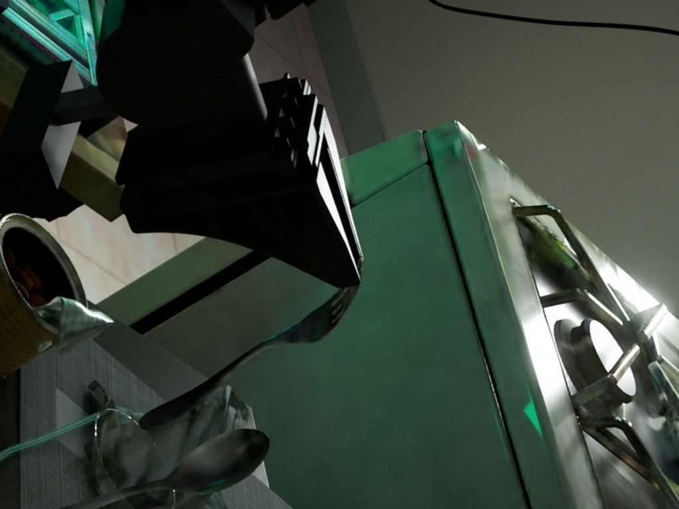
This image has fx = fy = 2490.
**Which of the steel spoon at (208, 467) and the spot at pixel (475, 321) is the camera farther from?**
The spot at pixel (475, 321).

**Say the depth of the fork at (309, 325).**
1.32 m.

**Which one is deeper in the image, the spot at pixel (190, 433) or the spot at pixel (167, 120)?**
The spot at pixel (190, 433).

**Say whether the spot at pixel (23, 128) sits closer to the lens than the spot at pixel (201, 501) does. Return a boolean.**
True

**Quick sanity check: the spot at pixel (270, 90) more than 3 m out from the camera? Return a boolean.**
False

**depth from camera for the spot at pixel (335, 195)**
1.28 m.

